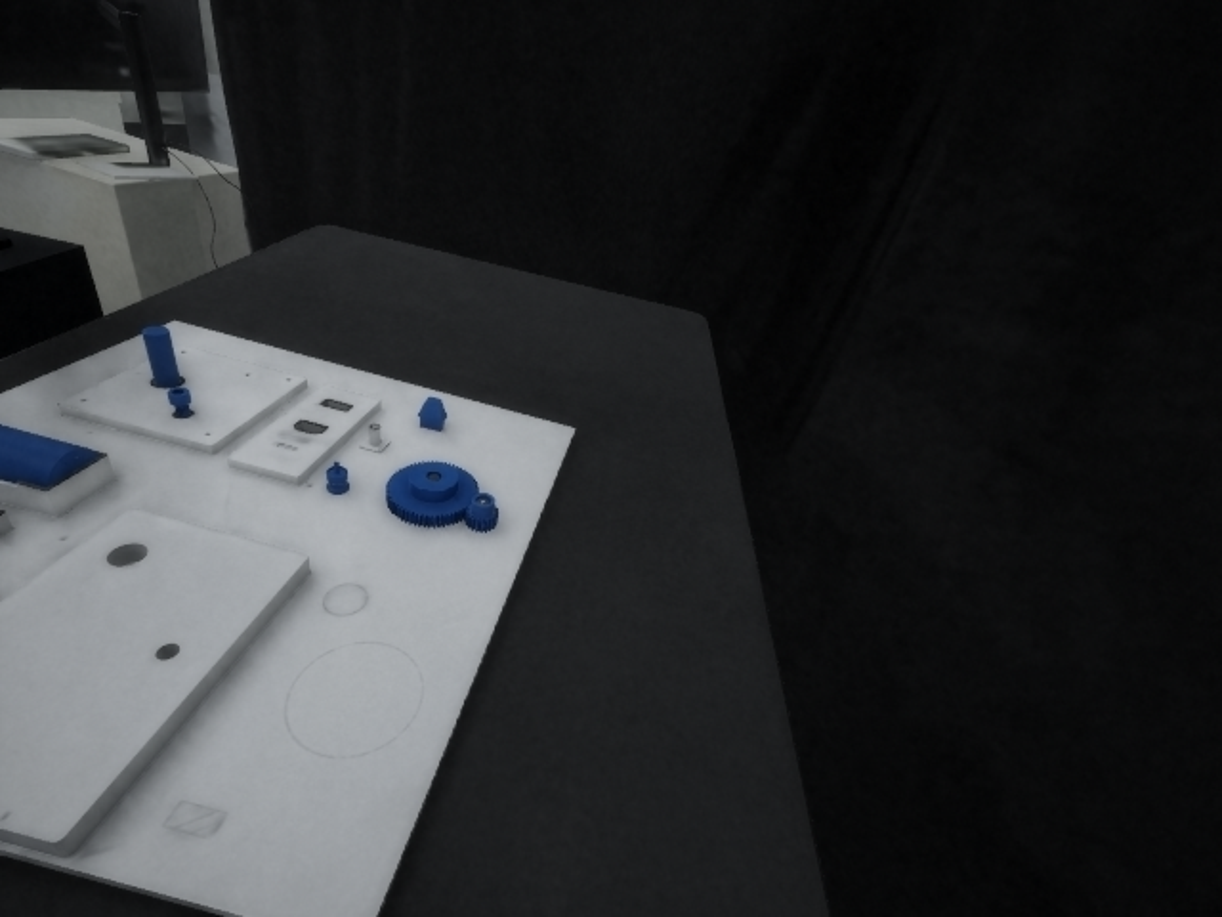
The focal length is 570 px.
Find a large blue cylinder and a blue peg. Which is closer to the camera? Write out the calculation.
Large blue cylinder: pixel (50, 457), depth: about 31.8 cm
Blue peg: pixel (167, 371), depth: about 42.4 cm
Comparison: 31.8 < 42.4
Closer to the camera: large blue cylinder
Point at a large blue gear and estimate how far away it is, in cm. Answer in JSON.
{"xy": [440, 495], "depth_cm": 38.6}
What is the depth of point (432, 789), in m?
0.258
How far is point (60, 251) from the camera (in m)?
0.607
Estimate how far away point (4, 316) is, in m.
0.559
